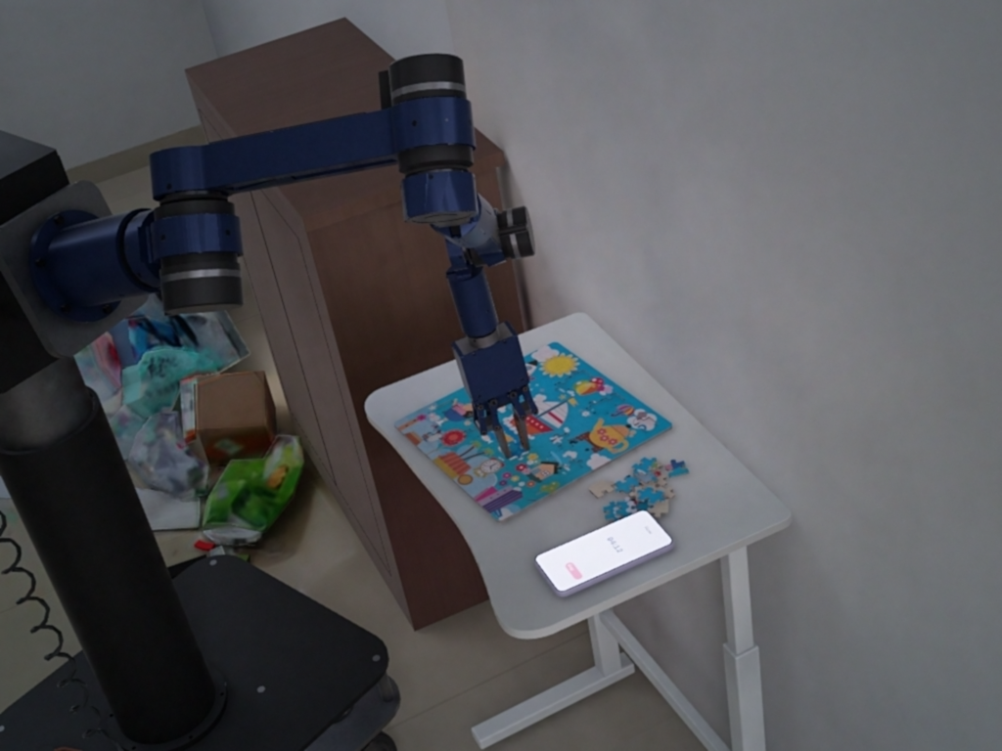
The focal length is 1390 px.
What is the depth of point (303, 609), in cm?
237.0
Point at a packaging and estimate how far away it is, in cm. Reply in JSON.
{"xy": [190, 405], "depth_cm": 339.9}
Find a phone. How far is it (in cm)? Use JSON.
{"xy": [634, 529], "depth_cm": 181.9}
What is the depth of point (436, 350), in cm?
250.8
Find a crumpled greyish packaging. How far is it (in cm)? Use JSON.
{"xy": [176, 465], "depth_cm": 331.3}
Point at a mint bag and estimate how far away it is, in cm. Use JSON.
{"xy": [162, 388], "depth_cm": 344.9}
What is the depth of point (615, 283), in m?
2.10
